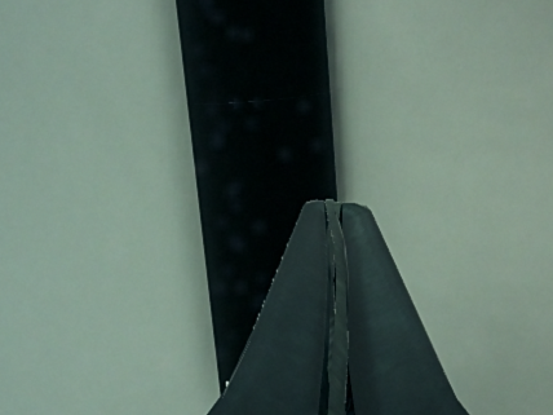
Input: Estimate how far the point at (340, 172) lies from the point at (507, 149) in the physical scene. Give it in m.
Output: The distance is about 0.04m.
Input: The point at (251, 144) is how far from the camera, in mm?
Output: The camera is 223mm from the point at (251, 144).
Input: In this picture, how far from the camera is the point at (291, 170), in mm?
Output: About 225mm from the camera.
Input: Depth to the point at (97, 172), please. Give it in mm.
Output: Estimated at 238mm.
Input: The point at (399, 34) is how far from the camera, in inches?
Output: It's roughly 9in from the lens.
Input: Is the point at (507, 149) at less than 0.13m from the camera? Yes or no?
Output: no
